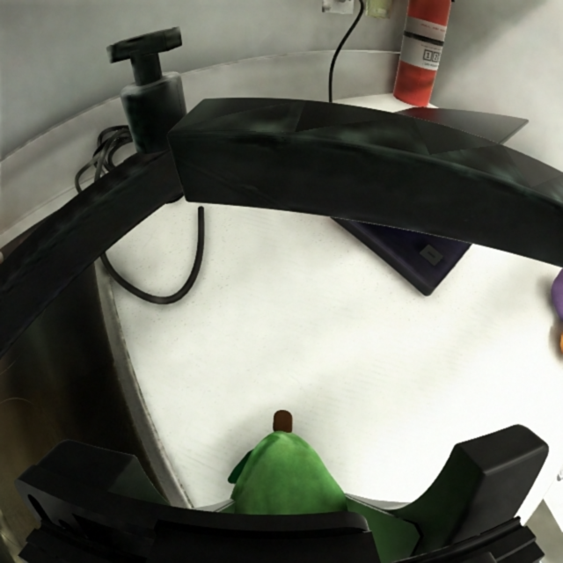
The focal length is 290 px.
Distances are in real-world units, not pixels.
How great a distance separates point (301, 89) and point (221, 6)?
20.7 centimetres

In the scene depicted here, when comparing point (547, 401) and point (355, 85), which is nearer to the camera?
point (547, 401)

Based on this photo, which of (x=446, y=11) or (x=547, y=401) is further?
(x=446, y=11)

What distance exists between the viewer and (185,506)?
139 millimetres

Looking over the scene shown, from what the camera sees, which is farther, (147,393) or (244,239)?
(244,239)

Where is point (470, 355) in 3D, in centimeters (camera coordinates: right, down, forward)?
(15.6, 6.2, 19.8)

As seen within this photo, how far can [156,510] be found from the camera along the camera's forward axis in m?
0.029

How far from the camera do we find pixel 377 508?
0.241 ft

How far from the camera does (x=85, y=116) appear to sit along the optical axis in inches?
11.04

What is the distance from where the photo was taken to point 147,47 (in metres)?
0.081

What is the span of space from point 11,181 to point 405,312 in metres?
0.518

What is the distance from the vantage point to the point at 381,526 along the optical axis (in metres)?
0.066

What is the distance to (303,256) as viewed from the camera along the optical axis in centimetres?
25.6

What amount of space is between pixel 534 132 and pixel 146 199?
69.0 cm

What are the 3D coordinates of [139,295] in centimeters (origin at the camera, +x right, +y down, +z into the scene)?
(-12.2, 1.2, 22.8)

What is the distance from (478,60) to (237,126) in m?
0.703

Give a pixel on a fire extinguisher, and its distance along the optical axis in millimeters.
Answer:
(431, 31), 341 millimeters

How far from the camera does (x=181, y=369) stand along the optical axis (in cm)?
19.8
